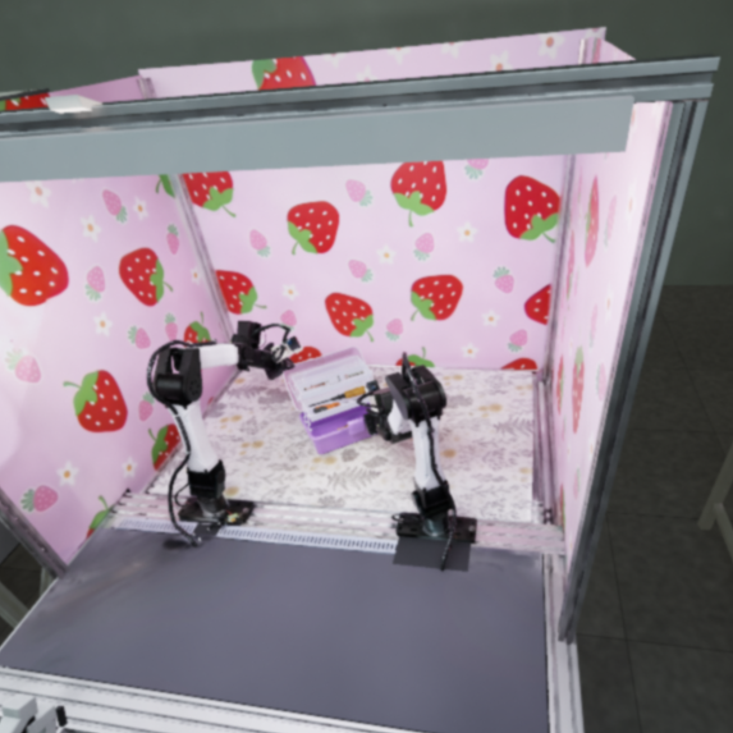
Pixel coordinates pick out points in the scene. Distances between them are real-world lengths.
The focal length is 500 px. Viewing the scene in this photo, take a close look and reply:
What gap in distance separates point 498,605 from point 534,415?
0.721 metres

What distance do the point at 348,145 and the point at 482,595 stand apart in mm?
926

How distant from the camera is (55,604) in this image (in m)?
1.195

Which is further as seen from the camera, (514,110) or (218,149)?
(218,149)

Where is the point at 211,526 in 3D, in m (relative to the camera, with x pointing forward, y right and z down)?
(1.326, -0.405, 0.433)

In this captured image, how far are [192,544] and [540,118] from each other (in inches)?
47.78

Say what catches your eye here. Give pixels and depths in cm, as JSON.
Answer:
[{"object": "purple clear tool box", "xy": [319, 429], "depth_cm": 163.3}]

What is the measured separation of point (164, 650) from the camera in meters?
1.048

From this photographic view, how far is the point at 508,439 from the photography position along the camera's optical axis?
147.1 centimetres

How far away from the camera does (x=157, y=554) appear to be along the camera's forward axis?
1281 millimetres

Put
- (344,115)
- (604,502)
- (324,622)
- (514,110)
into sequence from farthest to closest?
1. (324,622)
2. (604,502)
3. (344,115)
4. (514,110)

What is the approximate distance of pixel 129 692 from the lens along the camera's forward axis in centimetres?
98.5

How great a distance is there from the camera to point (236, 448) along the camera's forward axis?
161.2cm

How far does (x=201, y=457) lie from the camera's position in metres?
1.283

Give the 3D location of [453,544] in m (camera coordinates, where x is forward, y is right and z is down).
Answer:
(1.170, 0.215, 0.441)

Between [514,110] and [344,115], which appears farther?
[344,115]

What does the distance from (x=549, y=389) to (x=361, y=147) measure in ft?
4.601

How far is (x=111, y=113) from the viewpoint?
0.596 m
